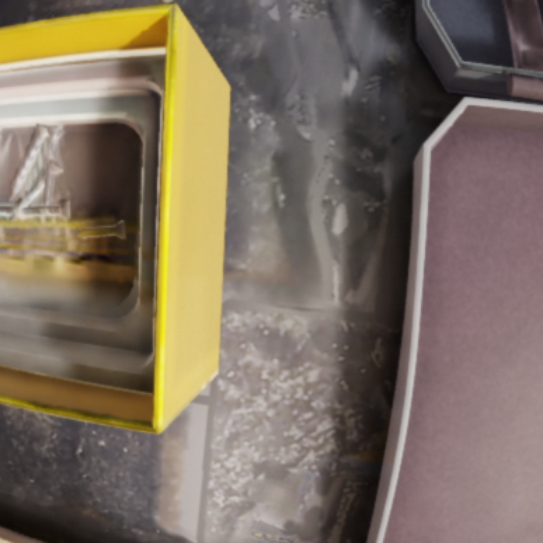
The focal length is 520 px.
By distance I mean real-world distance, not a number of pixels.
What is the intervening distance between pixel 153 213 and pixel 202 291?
0.071 ft

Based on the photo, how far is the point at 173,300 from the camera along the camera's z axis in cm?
10.0

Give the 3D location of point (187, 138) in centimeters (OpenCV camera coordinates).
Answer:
(-1.7, -2.7, 10.3)

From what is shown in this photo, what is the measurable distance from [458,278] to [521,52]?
3.46 inches

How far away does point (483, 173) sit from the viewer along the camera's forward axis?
18.1cm

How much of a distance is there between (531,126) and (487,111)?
2.6 centimetres

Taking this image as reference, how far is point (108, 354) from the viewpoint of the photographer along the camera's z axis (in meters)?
0.122

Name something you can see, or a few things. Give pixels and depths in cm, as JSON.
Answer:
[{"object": "yellow box", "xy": [178, 366], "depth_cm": 10.6}, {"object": "brownish-grey flat strip", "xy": [526, 37], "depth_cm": 16.9}]

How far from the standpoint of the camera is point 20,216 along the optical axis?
0.128 metres

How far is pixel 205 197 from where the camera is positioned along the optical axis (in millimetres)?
121

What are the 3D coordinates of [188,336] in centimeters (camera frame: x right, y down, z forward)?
(-1.8, 1.4, 11.3)

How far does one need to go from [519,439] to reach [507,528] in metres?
0.040

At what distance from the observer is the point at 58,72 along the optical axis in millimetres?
113

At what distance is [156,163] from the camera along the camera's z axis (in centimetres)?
11.8

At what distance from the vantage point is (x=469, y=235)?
7.19 inches
